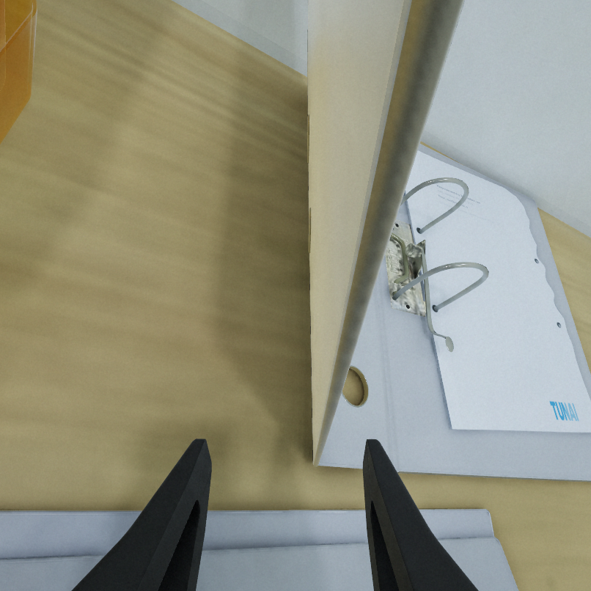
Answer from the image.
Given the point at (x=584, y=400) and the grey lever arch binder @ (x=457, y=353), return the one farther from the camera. the point at (x=584, y=400)
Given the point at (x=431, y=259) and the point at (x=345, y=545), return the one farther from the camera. the point at (x=431, y=259)
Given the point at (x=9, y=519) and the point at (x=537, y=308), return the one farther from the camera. the point at (x=537, y=308)
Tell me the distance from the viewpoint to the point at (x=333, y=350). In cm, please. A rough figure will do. approx. 8 centimetres
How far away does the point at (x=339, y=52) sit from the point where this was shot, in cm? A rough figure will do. approx. 6 centimetres
